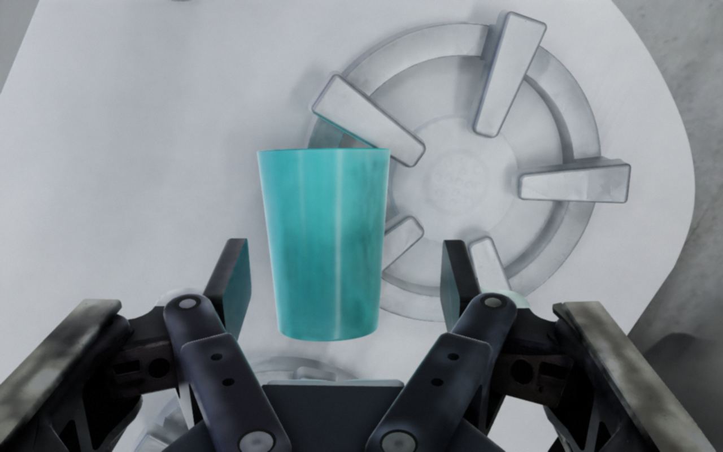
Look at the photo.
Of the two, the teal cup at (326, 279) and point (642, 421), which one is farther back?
teal cup at (326, 279)

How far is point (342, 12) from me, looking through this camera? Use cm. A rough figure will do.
26

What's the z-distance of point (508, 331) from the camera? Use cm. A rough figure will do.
15

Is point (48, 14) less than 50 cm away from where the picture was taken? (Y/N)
Y

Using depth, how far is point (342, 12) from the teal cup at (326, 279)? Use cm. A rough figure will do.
11

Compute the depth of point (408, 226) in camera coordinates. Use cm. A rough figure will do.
26

